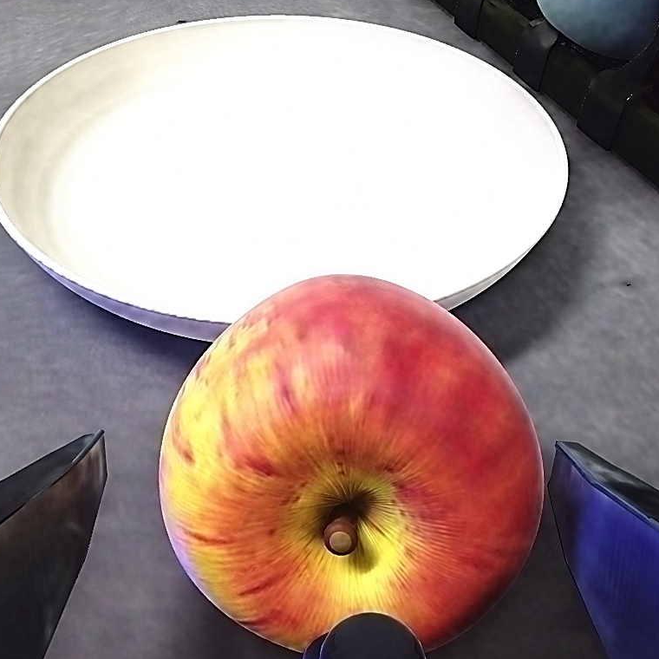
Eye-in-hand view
> Tell me how far into the scene the white plate at (128,172) sits, measured from the camera.
Around 26.5 centimeters.
> Point (557,151) or point (343,97): which one is nearer the camera?
Going with point (557,151).
> What's the range from the camera to point (623,547)?
Looks like 11.0 centimeters.
> Is point (545,61) further away from the camera than point (204,238)? Answer yes or no.
Yes
